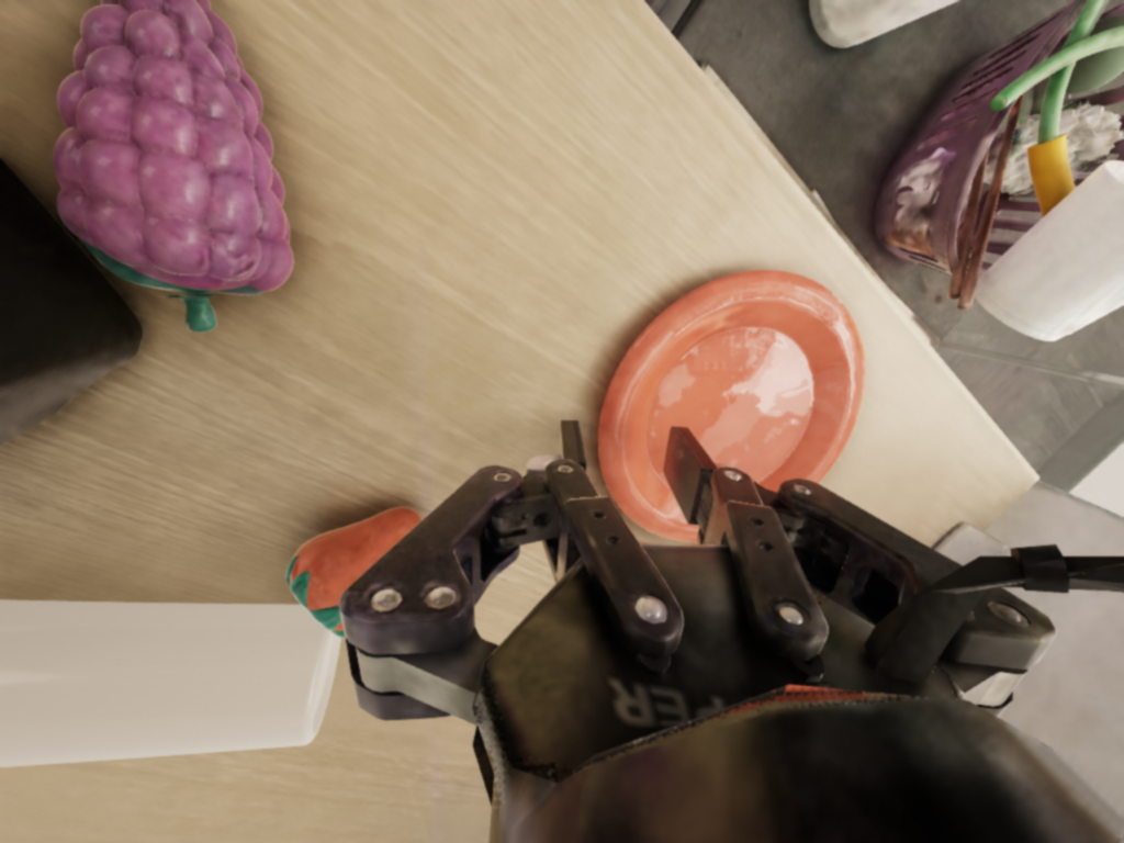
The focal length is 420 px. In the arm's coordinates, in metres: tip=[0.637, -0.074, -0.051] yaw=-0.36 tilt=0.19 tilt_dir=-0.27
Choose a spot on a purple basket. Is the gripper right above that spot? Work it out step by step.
Purple basket: pixel (958, 132)
Going straight down, the gripper lands at: (613, 434)
Offset right in the picture ≈ 0.338 m
Offset up in the picture ≈ 0.181 m
Picture right, in the arm's axes = (cos(yaw), sin(yaw)) = (cos(-0.36), sin(-0.36)) = (0.936, -0.352)
Picture up, in the arm's axes = (-sin(yaw), cos(yaw)) = (0.352, 0.936)
Move = offset right × picture right + offset up × picture up = 0.338 × (0.936, -0.352) + 0.181 × (0.352, 0.936) = (0.380, 0.050) m
New position = tip + move = (0.637, -0.074) + (0.380, 0.050) = (1.017, -0.024) m
Distance to move = √(0.380² + 0.050²) = 0.383 m
Lined up (within 0.02 m)? 0.383 ≥ 0.02, so no
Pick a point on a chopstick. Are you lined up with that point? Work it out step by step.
Chopstick: pixel (990, 201)
Going straight down, the gripper lands at: (613, 434)
Offset right in the picture ≈ 0.291 m
Offset up in the picture ≈ 0.120 m
Picture right, in the arm's axes = (cos(yaw), sin(yaw)) = (cos(-0.36), sin(-0.36)) = (0.936, -0.352)
Picture up, in the arm's axes = (-sin(yaw), cos(yaw)) = (0.352, 0.936)
Move = offset right × picture right + offset up × picture up = 0.291 × (0.936, -0.352) + 0.120 × (0.352, 0.936) = (0.315, 0.010) m
New position = tip + move = (0.637, -0.074) + (0.315, 0.010) = (0.952, -0.064) m
Distance to move = √(0.315² + 0.010²) = 0.315 m
Lined up (within 0.02 m)? 0.315 ≥ 0.02, so no
